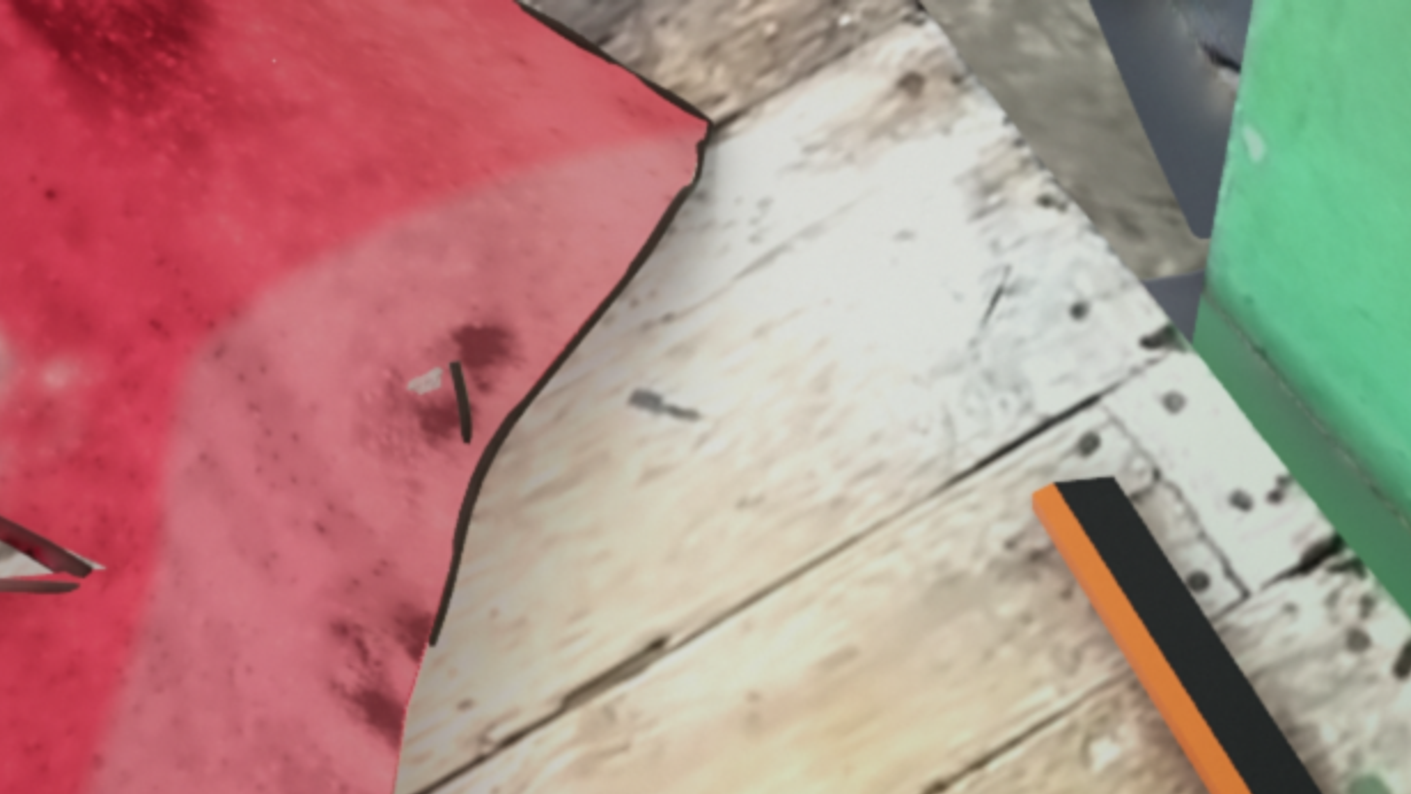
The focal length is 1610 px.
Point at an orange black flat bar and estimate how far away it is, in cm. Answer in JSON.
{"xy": [1162, 623], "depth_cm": 39.2}
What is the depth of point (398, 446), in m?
0.383
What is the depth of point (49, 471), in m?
0.387
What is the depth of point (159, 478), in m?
0.381
